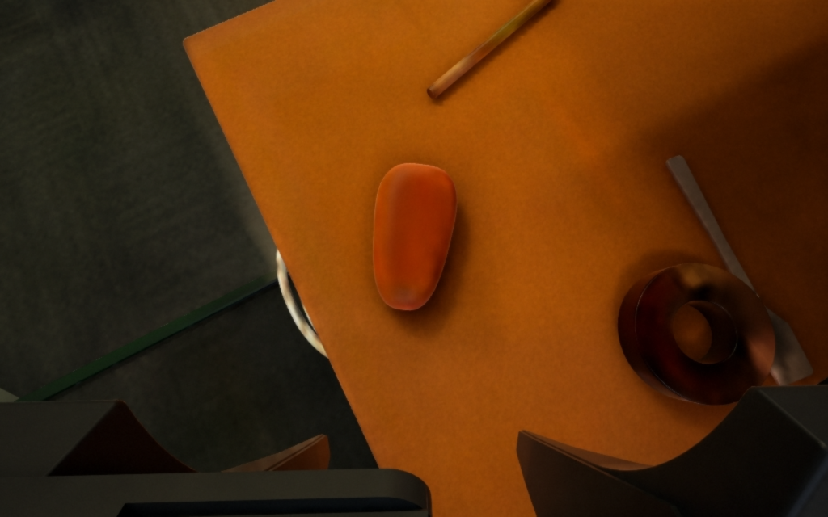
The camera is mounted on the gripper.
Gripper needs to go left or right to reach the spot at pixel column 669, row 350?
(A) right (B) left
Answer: A
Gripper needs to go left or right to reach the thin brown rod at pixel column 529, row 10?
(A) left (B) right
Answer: B
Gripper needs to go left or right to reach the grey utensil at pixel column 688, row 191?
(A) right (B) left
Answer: A
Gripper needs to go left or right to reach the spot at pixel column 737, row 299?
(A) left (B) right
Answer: B
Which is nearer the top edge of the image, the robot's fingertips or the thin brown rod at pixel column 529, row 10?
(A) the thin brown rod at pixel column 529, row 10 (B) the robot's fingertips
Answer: A
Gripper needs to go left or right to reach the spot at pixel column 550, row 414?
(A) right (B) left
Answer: A
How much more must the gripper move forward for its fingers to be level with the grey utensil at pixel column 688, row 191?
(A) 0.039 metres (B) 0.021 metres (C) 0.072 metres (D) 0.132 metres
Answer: D
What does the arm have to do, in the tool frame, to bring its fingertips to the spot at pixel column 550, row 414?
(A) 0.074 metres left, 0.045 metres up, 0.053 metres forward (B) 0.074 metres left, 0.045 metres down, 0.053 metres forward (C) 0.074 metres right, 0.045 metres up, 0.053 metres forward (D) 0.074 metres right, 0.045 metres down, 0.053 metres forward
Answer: D
